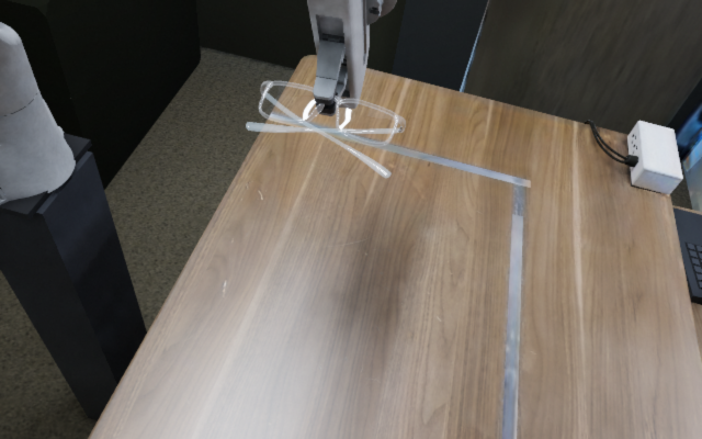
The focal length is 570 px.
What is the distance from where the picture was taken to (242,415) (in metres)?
0.671

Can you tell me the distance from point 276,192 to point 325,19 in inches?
18.27

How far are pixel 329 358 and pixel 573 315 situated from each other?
363 mm

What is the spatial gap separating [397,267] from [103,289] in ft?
1.947

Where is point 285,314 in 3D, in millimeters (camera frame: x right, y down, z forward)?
(-88, 128, 766)

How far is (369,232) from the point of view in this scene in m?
0.878

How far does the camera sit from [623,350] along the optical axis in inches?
31.22

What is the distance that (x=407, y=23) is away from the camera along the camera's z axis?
2.253m

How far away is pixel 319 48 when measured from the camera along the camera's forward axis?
49.0 centimetres

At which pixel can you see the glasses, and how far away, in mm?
(355, 111), 503 mm

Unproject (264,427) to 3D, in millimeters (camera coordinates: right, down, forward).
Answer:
(-101, 243, 665)

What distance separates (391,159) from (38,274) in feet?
2.083

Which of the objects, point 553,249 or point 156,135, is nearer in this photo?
point 553,249

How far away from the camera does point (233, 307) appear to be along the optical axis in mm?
763

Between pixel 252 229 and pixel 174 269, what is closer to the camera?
pixel 252 229

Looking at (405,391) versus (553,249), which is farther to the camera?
(553,249)

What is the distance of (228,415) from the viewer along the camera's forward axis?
0.669 meters

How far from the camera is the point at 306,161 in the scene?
3.159 ft
